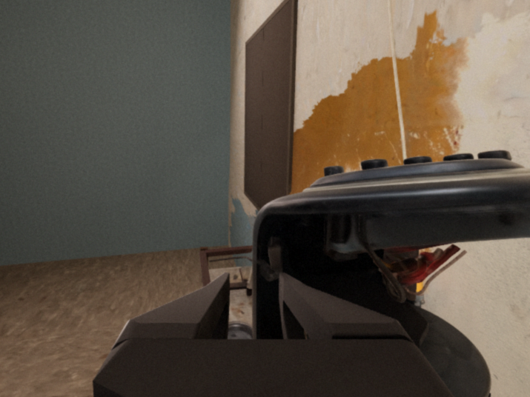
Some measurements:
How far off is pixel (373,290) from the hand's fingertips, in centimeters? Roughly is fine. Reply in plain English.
I estimate 9 cm.

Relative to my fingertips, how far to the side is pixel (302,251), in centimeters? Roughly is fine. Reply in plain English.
3 cm right, more or less.

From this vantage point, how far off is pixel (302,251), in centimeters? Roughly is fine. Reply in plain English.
Roughly 19 cm.

